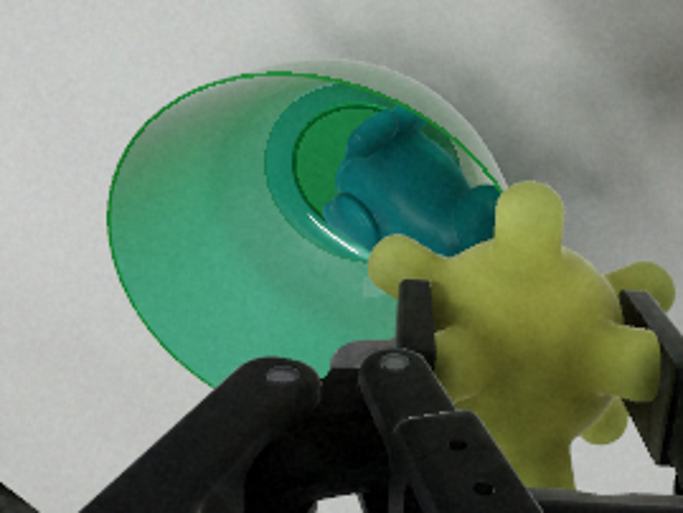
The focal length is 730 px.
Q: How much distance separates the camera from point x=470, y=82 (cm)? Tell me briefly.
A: The z-distance from the camera to point x=470, y=82 is 28.6 cm.
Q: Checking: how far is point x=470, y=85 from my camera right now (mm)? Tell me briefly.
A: The camera sees point x=470, y=85 at a depth of 287 mm.
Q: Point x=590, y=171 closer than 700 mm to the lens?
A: Yes
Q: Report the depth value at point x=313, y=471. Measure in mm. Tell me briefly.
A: The estimated depth of point x=313, y=471 from the camera is 119 mm.
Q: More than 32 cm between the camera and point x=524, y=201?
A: No
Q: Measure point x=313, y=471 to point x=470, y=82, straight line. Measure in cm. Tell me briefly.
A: The segment joining point x=313, y=471 and point x=470, y=82 has a length of 20.6 cm.
